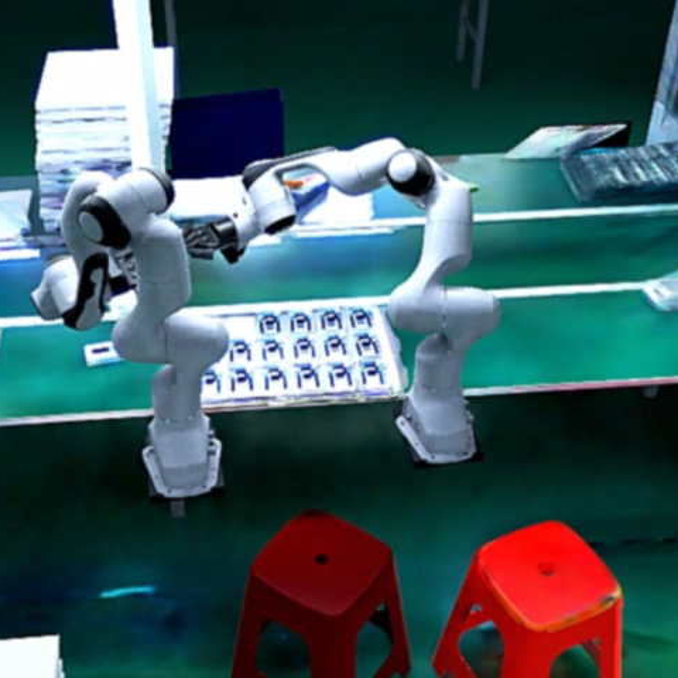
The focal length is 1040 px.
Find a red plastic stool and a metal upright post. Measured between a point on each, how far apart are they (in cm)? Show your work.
Red plastic stool: at (513, 577), depth: about 261.6 cm
Metal upright post: at (130, 62), depth: about 250.8 cm
Gap across the image: about 157.4 cm
Depth gap = 261.6 - 250.8 = 10.8 cm
Total distance = sqrt(gap across the image^2 + depth gap^2) = sqrt(157.4^2 + 10.8^2) = 157.8 cm
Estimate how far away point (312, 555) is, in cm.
267.1
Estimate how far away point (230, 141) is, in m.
3.547
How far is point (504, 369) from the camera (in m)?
2.772
